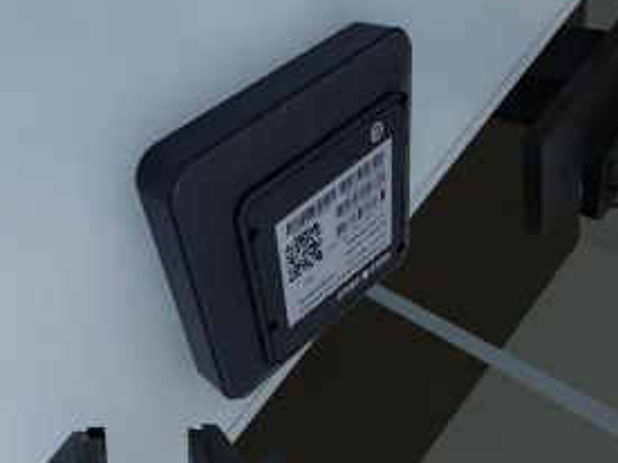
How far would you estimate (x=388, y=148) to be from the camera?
20.9 centimetres

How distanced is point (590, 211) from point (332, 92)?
12.09 inches

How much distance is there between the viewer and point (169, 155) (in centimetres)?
15.5

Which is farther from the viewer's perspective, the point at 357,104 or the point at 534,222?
the point at 534,222

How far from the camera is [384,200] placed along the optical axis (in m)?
0.221

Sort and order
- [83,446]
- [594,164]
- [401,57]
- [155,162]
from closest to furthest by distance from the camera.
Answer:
[83,446], [155,162], [401,57], [594,164]

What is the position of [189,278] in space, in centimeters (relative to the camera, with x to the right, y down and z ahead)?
(-3.7, 1.5, 17.2)

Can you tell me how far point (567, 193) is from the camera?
483 mm

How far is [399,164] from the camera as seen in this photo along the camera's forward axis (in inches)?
8.62

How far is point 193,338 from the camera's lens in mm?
202

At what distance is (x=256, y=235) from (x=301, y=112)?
4.0cm

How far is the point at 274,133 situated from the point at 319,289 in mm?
67

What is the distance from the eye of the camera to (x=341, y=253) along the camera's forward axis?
0.214 meters

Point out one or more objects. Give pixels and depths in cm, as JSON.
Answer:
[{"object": "black square electronics", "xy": [332, 186], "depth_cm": 19.2}]

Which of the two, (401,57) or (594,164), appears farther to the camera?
(594,164)

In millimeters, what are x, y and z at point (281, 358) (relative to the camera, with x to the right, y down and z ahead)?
(-12, 46, 212)

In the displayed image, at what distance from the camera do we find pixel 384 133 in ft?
0.665

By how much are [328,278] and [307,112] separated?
6.5 cm
